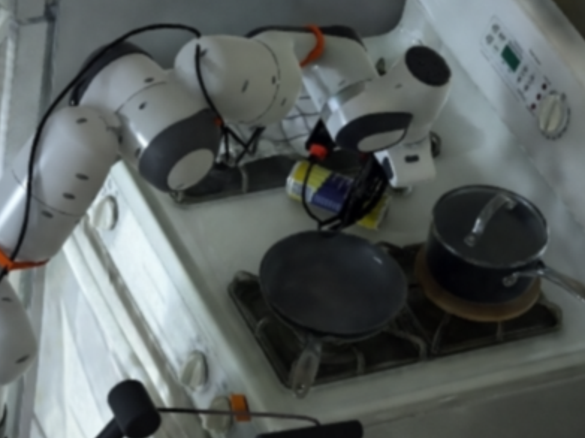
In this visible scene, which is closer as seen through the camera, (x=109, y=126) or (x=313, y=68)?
(x=109, y=126)

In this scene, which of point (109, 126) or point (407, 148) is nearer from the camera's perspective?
point (109, 126)

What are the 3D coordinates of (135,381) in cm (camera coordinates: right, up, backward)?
(-18.5, -19.2, -303.0)

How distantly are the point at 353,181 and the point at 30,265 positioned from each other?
2.114ft

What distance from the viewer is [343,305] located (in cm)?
356.4

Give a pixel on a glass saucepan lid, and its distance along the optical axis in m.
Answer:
[482,233], 3.559 m

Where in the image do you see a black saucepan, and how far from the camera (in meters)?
[451,278], 3.566 meters

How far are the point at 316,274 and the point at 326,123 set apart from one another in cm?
25.0

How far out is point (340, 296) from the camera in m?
3.577

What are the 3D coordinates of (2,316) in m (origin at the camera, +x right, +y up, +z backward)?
(-0.356, -0.119, -3.158)

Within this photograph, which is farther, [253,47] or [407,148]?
[407,148]

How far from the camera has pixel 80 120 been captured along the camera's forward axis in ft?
10.229

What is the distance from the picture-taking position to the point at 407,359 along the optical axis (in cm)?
356.2

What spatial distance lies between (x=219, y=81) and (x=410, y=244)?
65.4cm

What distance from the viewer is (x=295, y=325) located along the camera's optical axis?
3475mm

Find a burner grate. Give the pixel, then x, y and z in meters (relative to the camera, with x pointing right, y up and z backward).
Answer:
[235,302], at (-0.079, -0.117, -3.591)

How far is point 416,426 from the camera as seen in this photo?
11.560ft

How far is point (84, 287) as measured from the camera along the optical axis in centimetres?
378.4

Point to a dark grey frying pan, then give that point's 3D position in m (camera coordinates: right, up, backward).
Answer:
(322, 284), at (0.042, -0.092, -3.590)

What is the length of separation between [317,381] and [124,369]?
1.512 ft

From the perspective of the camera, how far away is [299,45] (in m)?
3.406
